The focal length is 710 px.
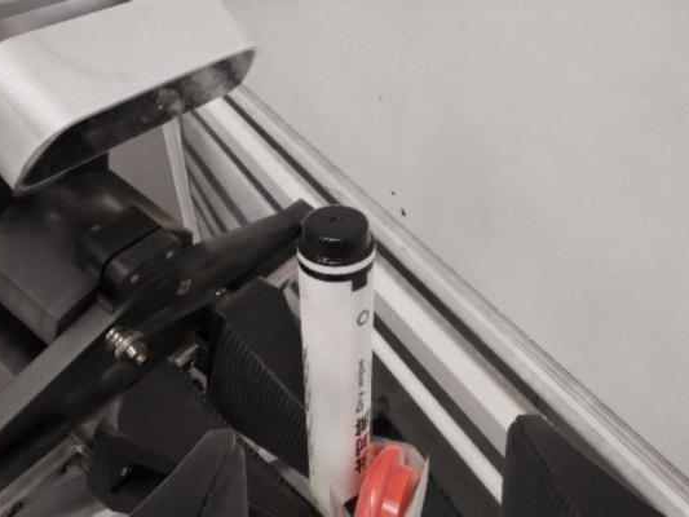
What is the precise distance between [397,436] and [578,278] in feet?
3.400

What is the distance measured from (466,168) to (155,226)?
14.5 centimetres

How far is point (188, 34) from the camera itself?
0.169 meters

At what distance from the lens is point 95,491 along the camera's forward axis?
19.5 centimetres

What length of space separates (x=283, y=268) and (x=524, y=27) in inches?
4.43

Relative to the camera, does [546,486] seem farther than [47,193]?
No

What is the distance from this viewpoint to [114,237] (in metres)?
0.180

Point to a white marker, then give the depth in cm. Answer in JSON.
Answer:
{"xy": [343, 305], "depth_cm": 13.8}

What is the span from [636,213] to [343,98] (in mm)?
204

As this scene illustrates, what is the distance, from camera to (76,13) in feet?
0.522

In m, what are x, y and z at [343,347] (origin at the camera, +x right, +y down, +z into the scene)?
(0.000, 0.018, 0.145)

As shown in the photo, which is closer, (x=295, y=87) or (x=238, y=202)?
(x=295, y=87)

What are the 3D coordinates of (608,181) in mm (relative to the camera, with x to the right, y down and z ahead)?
(81, -24, 216)

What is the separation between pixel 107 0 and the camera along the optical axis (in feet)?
0.543

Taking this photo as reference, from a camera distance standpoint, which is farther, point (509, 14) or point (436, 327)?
point (436, 327)

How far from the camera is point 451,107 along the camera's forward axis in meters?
0.284

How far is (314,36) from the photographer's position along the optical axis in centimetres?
38.7

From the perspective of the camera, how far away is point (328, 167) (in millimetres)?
426
